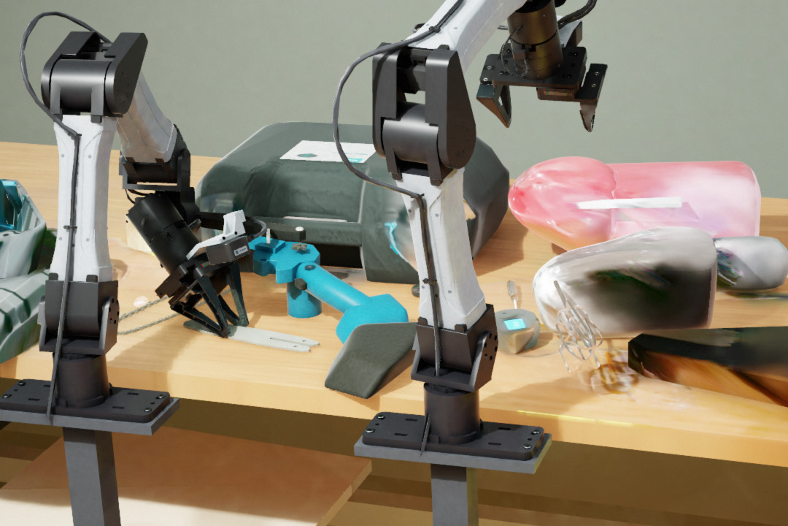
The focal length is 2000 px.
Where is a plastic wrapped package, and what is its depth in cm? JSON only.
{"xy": [599, 281], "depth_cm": 247.8}
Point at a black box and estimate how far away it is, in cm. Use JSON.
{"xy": [786, 361], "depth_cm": 235.4}
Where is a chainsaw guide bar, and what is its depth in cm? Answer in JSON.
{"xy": [279, 343], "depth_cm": 253.4}
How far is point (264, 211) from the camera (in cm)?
276.8
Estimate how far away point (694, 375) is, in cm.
237.2
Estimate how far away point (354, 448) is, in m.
2.260
